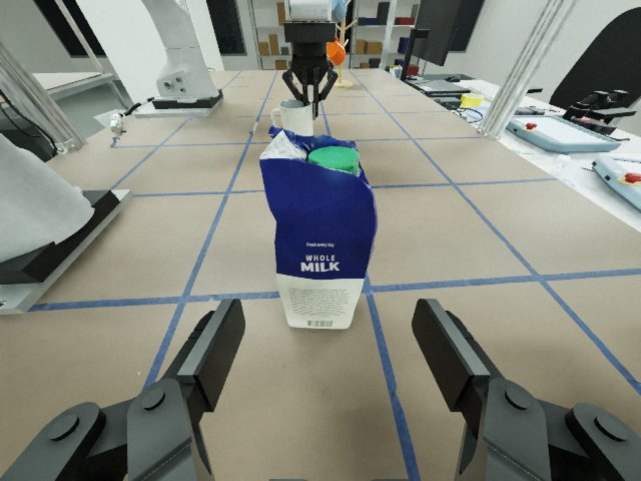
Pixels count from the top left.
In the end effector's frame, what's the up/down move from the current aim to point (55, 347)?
Down 12.9 centimetres.
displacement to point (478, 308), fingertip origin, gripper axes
Right 19.2 centimetres; down 11.3 centimetres; forward 11.2 centimetres.
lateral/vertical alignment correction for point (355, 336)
Right 3.5 centimetres; down 12.5 centimetres.
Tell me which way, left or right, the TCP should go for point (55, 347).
Left.
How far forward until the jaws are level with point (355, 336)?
About 8.1 centimetres.
